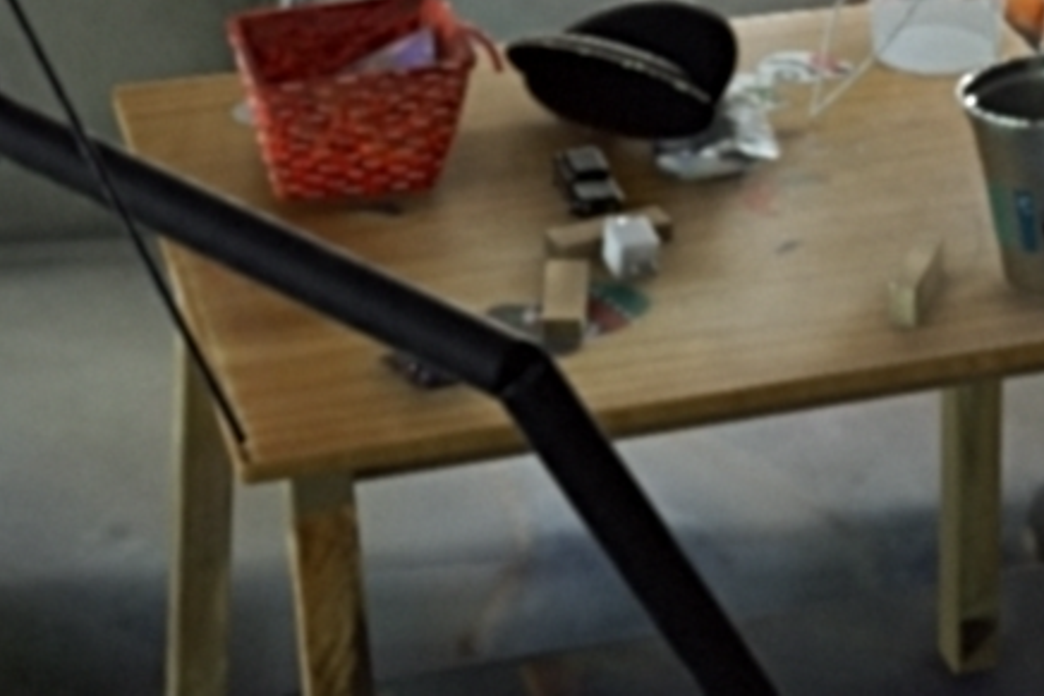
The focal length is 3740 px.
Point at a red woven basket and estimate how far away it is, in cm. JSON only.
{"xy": [298, 51], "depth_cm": 238.3}
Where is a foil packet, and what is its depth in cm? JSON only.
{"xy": [743, 144], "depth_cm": 236.4}
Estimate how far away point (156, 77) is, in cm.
323.8
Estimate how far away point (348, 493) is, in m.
2.068
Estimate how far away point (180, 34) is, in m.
3.242
